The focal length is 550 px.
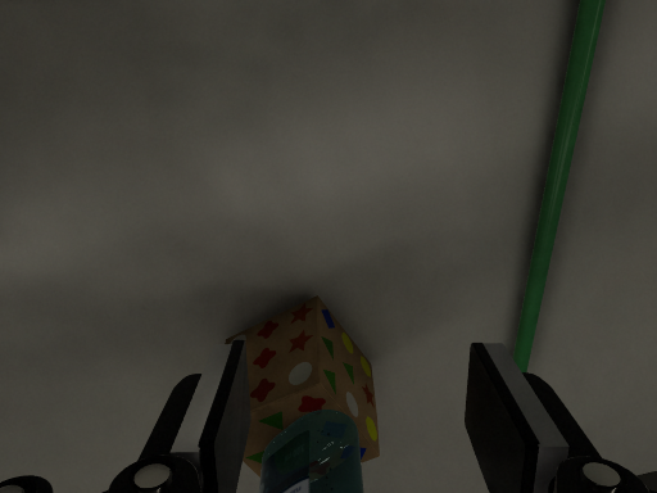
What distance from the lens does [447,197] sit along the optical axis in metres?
0.228

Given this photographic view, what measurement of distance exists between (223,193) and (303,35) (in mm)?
70

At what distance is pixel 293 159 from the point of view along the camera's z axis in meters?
0.217

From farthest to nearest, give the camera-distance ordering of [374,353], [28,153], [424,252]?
[374,353] > [424,252] > [28,153]

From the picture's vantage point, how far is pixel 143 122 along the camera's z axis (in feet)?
0.678

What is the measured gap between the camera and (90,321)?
0.261 m

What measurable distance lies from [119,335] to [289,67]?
155 millimetres

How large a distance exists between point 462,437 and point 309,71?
0.743 ft

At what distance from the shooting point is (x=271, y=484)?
206 mm

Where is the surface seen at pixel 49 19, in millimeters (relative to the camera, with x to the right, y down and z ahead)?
(-94, -76, 186)

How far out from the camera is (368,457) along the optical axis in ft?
0.777

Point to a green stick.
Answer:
(537, 285)

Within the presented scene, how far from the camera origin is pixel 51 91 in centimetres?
19.9

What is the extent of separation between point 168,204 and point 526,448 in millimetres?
177

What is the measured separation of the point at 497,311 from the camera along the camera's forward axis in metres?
0.264

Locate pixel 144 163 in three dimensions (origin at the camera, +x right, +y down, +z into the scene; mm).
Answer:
(-72, -32, 216)

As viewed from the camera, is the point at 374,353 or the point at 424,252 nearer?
the point at 424,252
